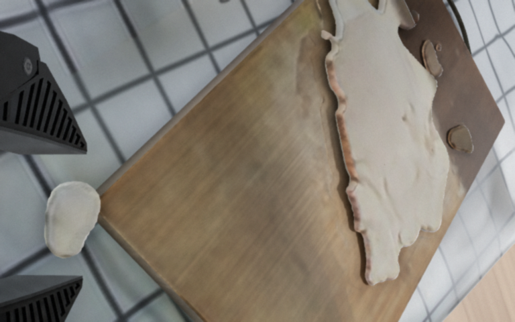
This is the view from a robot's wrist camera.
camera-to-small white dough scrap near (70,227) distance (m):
0.220
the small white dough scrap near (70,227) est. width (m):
0.024
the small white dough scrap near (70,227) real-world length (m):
0.034
